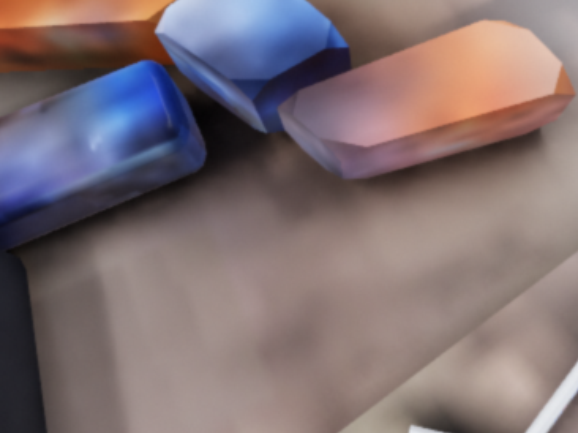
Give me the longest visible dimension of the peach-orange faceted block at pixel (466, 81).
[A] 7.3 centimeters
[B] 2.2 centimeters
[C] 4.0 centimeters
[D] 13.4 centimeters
C
